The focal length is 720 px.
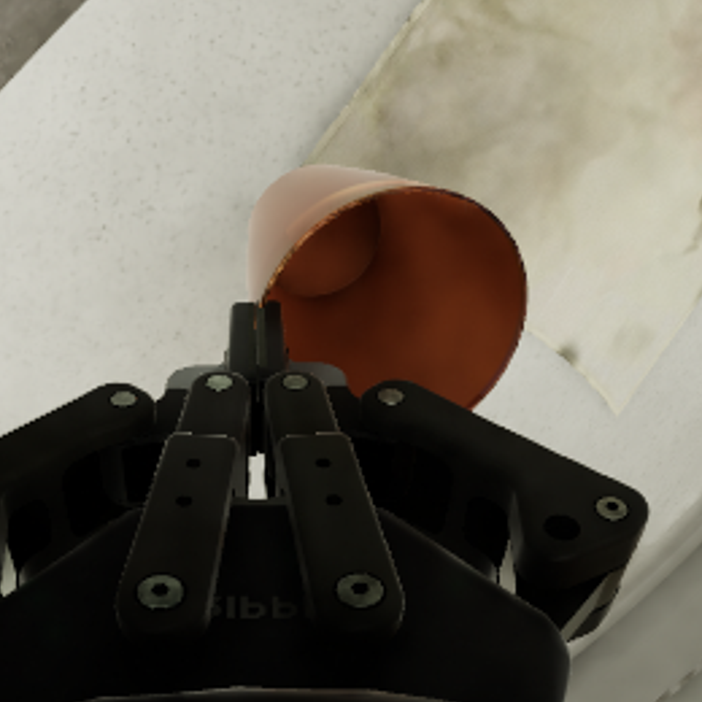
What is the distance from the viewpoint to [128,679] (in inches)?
3.20

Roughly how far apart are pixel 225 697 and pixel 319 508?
50mm

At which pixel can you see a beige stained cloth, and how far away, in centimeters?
[611,6], 31.6 centimeters

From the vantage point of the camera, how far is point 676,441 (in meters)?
0.509

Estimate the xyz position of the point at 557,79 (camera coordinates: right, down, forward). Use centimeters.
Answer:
(10.5, -12.8, 32.6)

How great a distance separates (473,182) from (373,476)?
0.754 ft

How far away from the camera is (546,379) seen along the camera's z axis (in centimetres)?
42.3

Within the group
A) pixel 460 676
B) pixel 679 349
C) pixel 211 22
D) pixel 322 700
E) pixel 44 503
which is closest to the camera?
pixel 322 700

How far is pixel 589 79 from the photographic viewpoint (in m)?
0.332

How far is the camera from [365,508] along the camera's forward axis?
10.5 centimetres

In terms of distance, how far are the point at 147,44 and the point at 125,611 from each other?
0.239 meters

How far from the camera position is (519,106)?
1.068 ft

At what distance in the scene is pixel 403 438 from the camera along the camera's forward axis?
0.434ft

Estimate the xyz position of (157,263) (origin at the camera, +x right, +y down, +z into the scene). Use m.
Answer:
(-0.085, -0.038, 0.307)

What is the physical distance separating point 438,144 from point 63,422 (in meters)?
0.244

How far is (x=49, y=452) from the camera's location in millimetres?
116

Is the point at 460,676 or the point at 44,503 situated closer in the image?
the point at 460,676

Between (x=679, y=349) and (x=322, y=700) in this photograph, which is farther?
(x=679, y=349)
